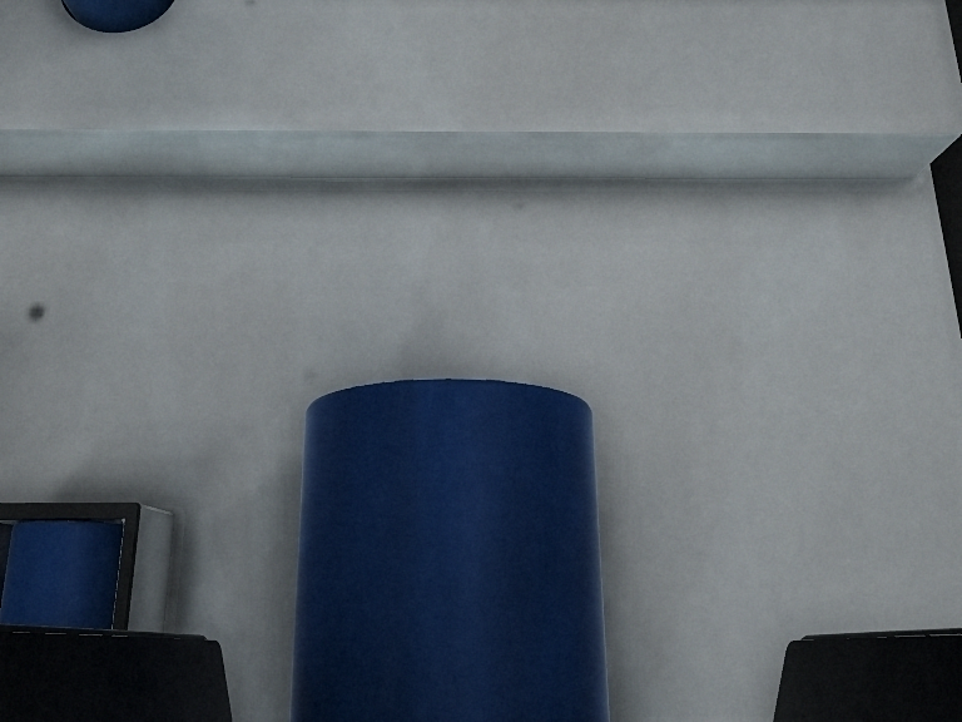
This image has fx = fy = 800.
Would you say pixel (928, 330) is left or right of the gripper? Right
Pixel (630, 593) is to the right of the end effector, true? Write 1 for yes and 0 for no. 1
What forward distance along the approach axis separates the fingertips from pixel (487, 97) (mm)? Roughly 54 mm
